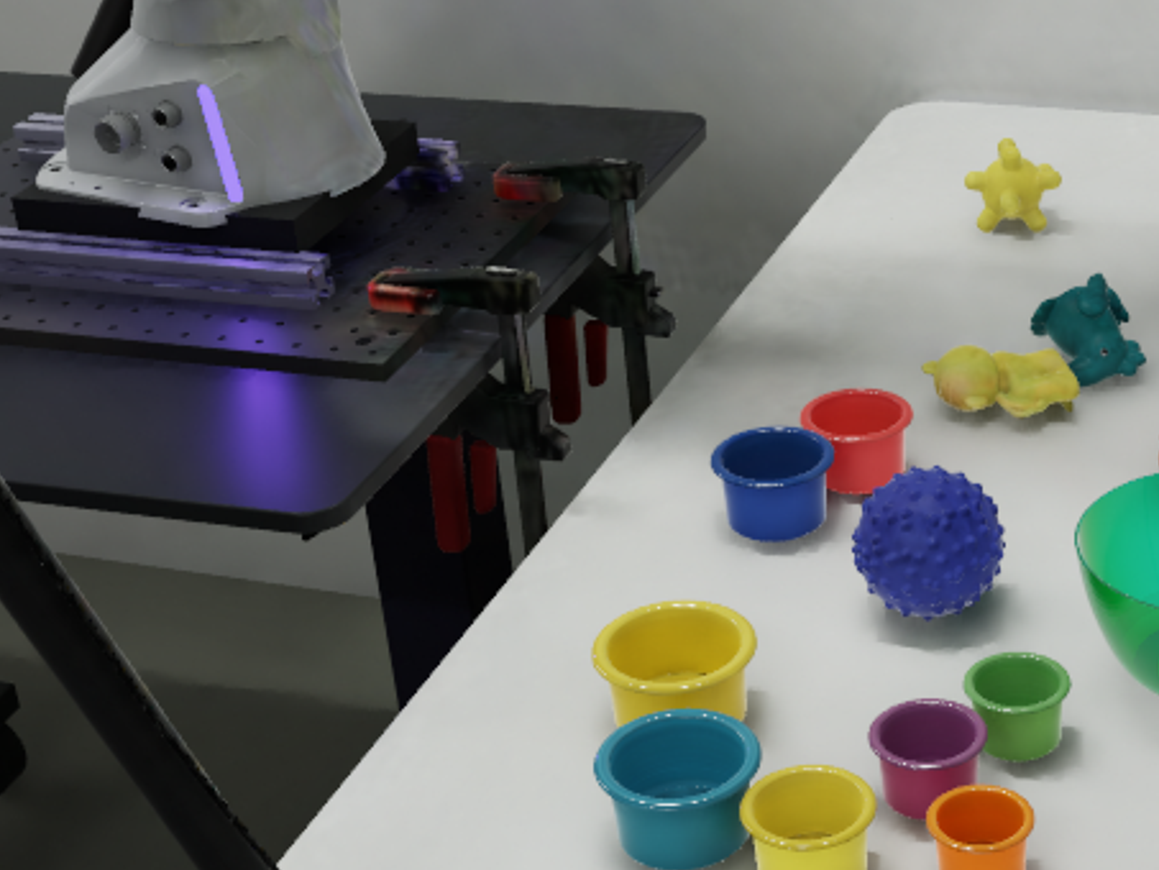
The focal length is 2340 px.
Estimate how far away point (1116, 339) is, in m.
1.55
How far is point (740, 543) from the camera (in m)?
1.40
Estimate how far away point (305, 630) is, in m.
2.48
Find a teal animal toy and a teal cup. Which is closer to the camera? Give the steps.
Teal animal toy: at (1098, 336), depth ≈ 155.1 cm
Teal cup: at (697, 791), depth ≈ 118.0 cm
Comparison: 118.0 < 155.1
Closer to the camera: teal cup
